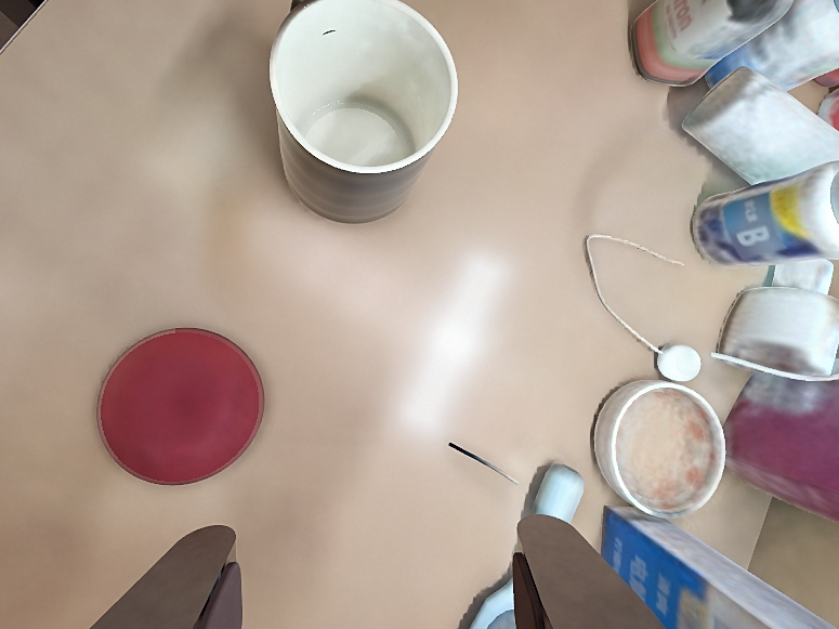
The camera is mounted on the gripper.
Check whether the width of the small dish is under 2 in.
No
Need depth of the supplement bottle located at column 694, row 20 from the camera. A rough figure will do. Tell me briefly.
Estimated at 10 in.
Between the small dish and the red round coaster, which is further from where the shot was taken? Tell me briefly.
The small dish lies farther out.
